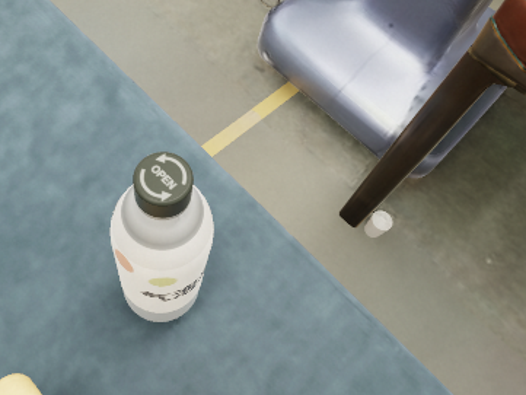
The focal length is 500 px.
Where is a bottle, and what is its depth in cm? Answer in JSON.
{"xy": [175, 254], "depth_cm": 27.6}
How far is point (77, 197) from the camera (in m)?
0.457
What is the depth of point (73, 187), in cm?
46.2
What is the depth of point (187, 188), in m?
0.246
